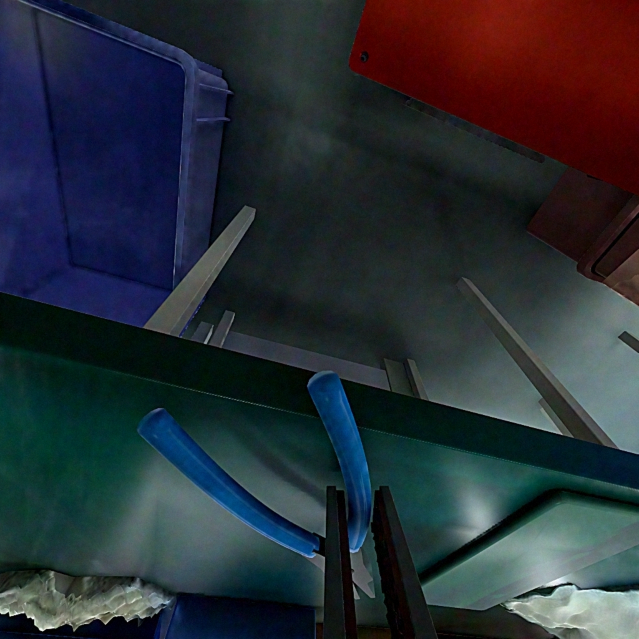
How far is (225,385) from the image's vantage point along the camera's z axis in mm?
114

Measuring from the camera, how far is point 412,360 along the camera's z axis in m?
1.07

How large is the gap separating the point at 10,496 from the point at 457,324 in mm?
1039

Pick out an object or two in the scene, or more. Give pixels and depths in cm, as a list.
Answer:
- blue handled pliers (163, 430): 8.3 cm
- crumpled off-white rag (43, 601): 21.0 cm

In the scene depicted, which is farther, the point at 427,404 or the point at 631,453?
the point at 631,453

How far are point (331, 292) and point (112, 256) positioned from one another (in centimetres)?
63.8

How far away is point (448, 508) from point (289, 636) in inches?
7.93

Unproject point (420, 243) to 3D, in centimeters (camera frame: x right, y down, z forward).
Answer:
(28.1, -21.2, 83.3)

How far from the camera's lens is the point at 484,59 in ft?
1.37

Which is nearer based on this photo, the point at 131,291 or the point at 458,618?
the point at 458,618

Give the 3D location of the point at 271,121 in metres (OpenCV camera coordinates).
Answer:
(-0.107, -0.446, 0.677)

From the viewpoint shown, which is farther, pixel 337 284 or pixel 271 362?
pixel 337 284

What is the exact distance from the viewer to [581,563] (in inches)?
7.16

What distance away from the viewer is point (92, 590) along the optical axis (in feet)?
0.70

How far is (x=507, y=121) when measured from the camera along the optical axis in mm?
459

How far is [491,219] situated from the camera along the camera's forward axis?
0.80 m

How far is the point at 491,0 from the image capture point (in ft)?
1.26

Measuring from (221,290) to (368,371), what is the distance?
1.754ft
